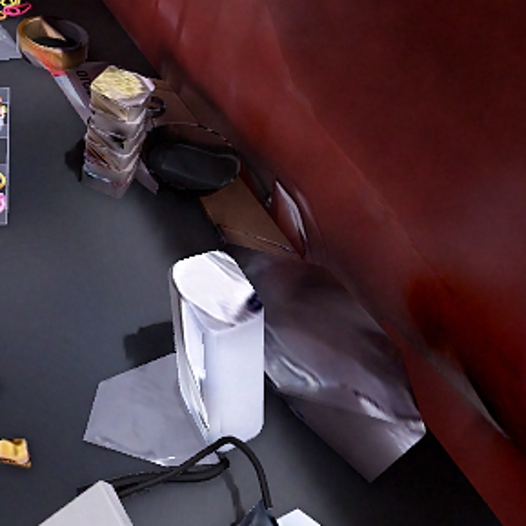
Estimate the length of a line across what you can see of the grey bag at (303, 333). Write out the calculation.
True size: about 25.8 cm
Edge pixels: (224, 245), (407, 450)
Size in pixels = sqrt((407 - 224)^2 + (450 - 245)^2) = 275 px
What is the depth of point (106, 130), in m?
0.62
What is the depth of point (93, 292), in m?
0.58
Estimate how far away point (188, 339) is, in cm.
44.8
